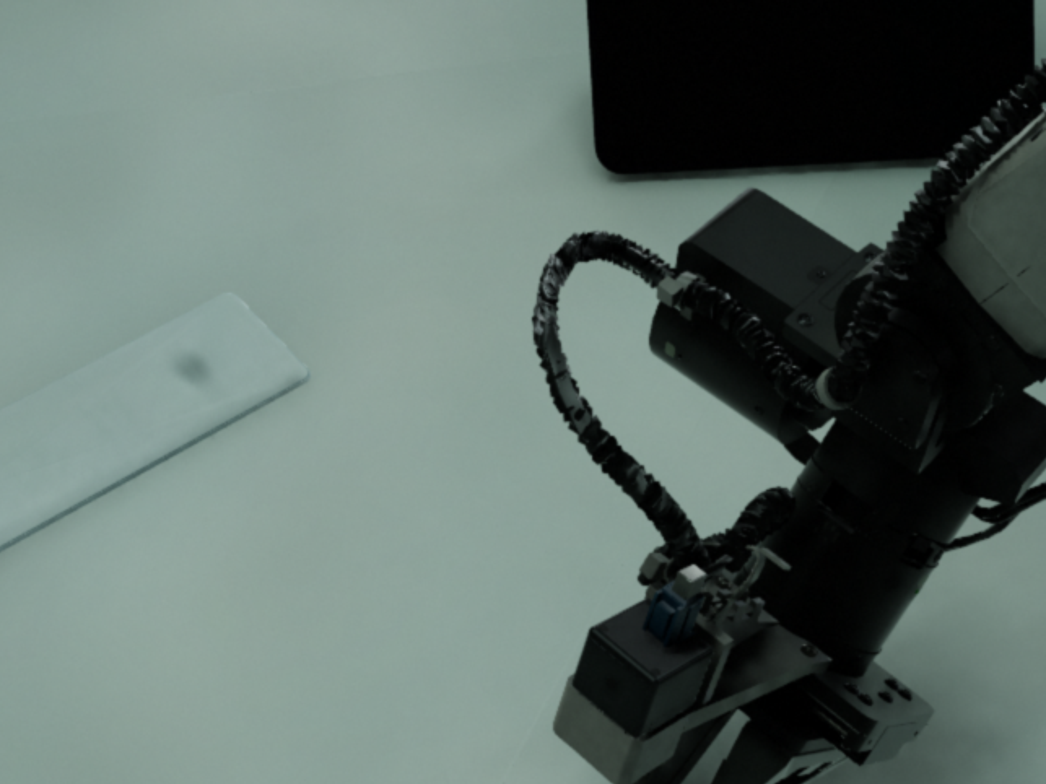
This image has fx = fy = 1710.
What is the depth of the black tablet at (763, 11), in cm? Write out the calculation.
Real size: about 22.5 cm
Opposite edges: (587, 18), (1034, 2)
Size in pixels = sqrt((1034 - 587)^2 + (18 - 2)^2) = 447 px
Distance from the camera = focal length * real size / size in pixels = 1710 * 22.5 / 447 = 86.1 cm
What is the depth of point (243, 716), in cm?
66.3
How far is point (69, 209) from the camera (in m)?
0.837
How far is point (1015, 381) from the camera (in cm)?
49.1
